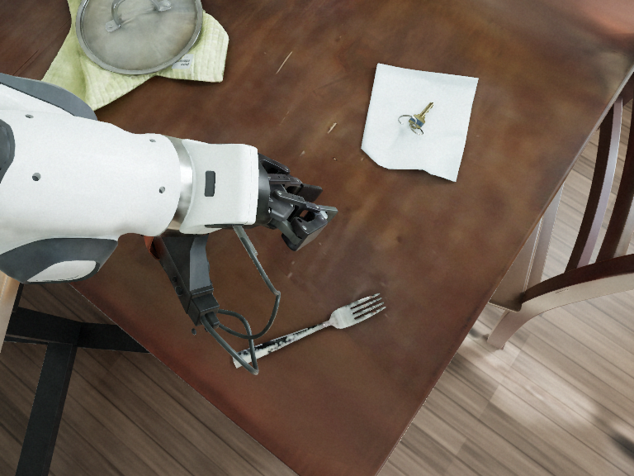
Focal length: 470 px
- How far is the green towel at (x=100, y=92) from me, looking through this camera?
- About 677 millimetres from the camera.
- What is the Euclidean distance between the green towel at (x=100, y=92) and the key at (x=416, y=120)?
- The distance is about 456 millimetres.
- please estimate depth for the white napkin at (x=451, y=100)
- The depth is 676 millimetres.
